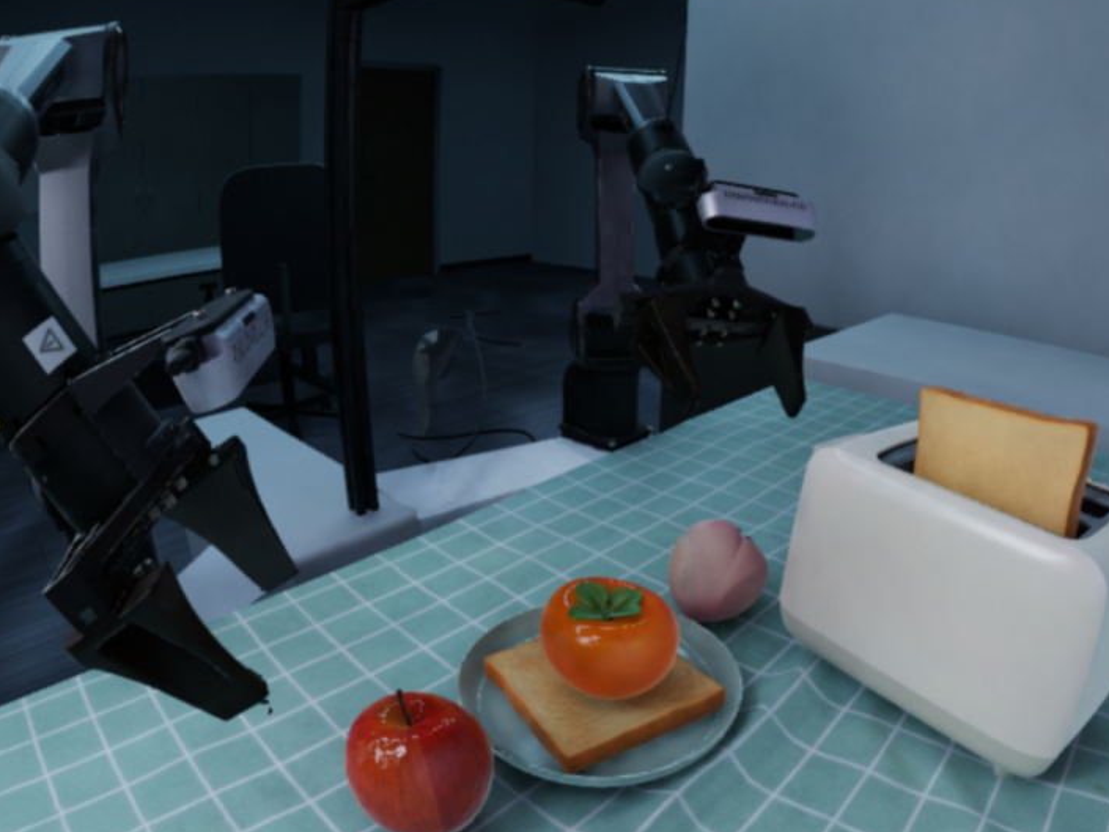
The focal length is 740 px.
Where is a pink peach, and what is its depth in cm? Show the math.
Location: (719, 590)
Edge pixels: (693, 525), (737, 614)
Apparent span = sqrt((737 - 693)^2 + (614 - 525)^2) = 99 px
Actual span: about 7.5 cm
Distance = focal length * actual span / apparent span = 740 * 7.5 / 99 = 56.1 cm
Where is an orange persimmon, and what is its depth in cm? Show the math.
Location: (604, 628)
Edge pixels: (539, 627), (677, 650)
Apparent span = sqrt((677 - 539)^2 + (650 - 627)^2) = 140 px
Actual span: about 8.2 cm
Distance = focal length * actual span / apparent span = 740 * 8.2 / 140 = 43.3 cm
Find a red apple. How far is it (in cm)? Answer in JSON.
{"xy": [398, 760], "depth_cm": 30.7}
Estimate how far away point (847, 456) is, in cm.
44.4
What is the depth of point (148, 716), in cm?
38.1
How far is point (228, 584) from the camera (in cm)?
61.9
